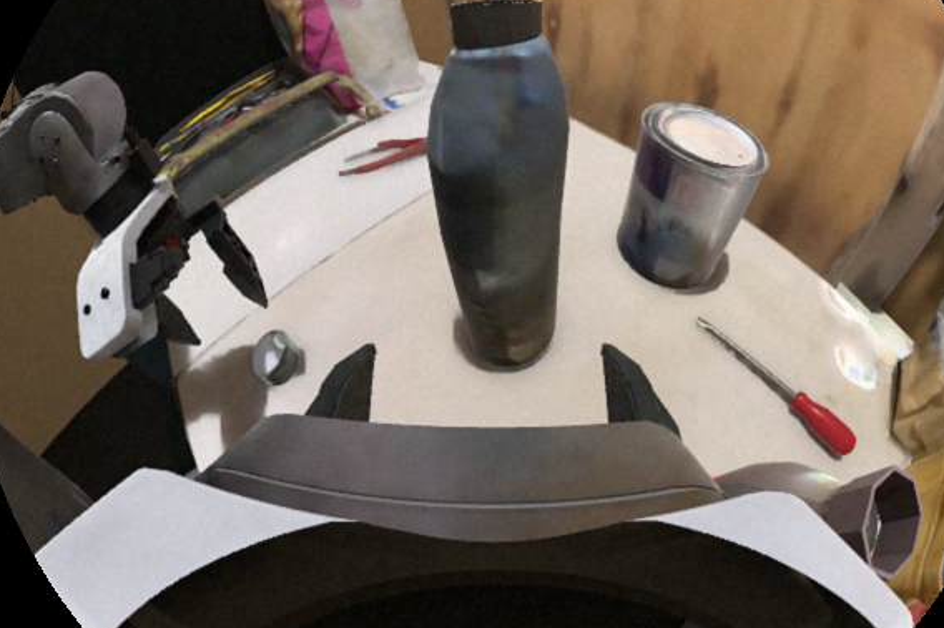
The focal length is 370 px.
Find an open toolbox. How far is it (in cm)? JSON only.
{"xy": [238, 170], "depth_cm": 45.9}
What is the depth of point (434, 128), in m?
0.153
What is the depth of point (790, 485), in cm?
7.8
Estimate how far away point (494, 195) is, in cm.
15.9
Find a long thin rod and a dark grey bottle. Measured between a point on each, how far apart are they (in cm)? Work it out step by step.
Long thin rod: at (309, 83), depth ≈ 45.3 cm
Dark grey bottle: at (484, 233), depth ≈ 17.6 cm
Difference in the image plane ≈ 41.5 cm
Depth difference = 45.3 - 17.6 = 27.7 cm
Straight-line distance = √(difference in the image plane² + depth difference²) = √(41.5² + 27.7²) = 49.9 cm
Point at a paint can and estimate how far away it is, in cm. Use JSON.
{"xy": [685, 245], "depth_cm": 26.8}
